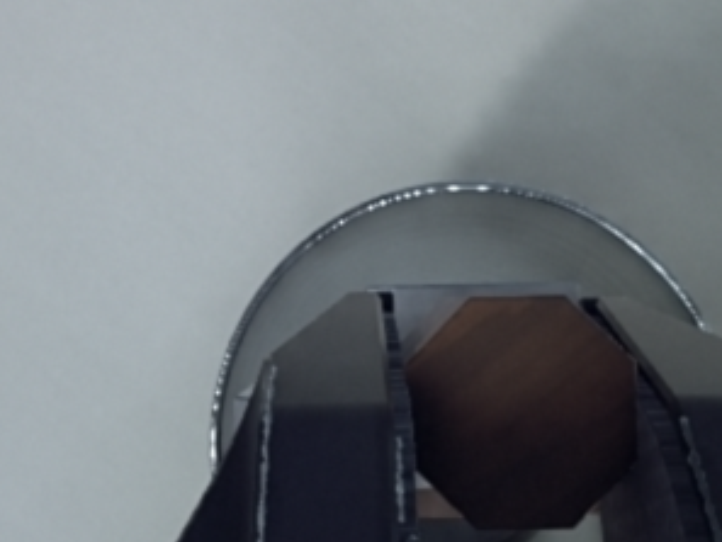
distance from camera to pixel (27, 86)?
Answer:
24.9 centimeters
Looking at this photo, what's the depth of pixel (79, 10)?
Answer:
25.0 centimeters
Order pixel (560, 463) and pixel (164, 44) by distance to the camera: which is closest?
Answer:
pixel (560, 463)
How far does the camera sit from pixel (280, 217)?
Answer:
24.5 centimeters
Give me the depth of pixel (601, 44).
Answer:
24.7 centimeters
